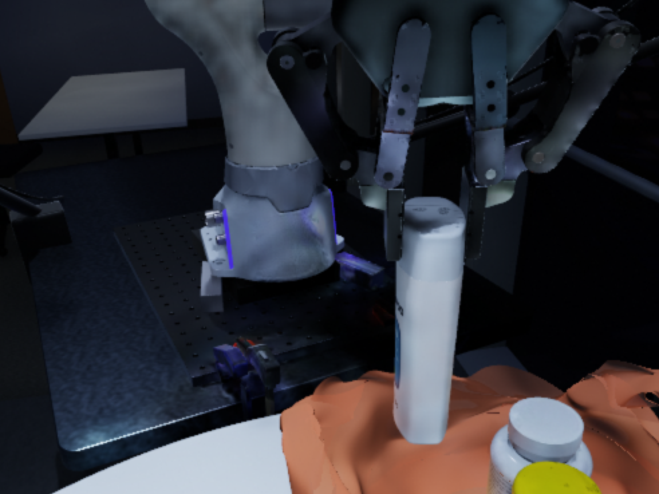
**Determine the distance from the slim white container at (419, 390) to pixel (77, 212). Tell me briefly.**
The distance separating the slim white container at (419, 390) and pixel (77, 212) is roughly 958mm.

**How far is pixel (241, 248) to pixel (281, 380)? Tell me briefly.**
The straight-line distance between pixel (241, 248) and pixel (281, 380) is 181mm.

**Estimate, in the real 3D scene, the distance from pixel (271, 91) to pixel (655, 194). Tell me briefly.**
The vector from pixel (271, 91) to pixel (655, 194) has a length of 1035mm.

